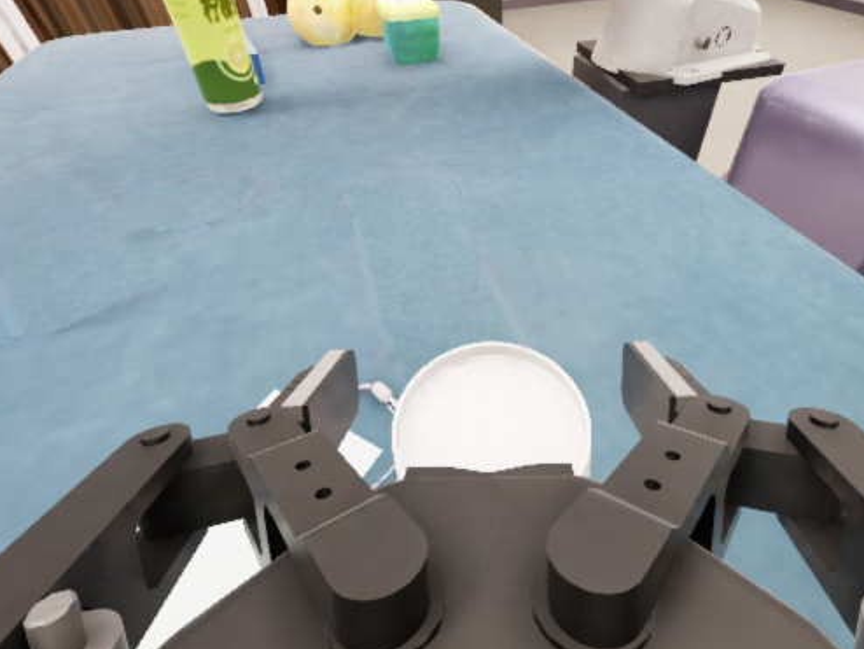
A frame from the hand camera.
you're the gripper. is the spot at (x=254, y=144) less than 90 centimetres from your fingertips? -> Yep
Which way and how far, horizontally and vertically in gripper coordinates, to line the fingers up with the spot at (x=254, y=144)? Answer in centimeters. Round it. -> 23 centimetres left; 9 centimetres up
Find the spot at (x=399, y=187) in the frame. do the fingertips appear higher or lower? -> Lower
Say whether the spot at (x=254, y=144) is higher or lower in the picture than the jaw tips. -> Higher
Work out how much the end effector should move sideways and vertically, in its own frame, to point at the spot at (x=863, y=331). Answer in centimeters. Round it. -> 21 centimetres right; 3 centimetres down
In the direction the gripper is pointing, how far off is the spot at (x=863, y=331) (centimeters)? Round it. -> 10 centimetres
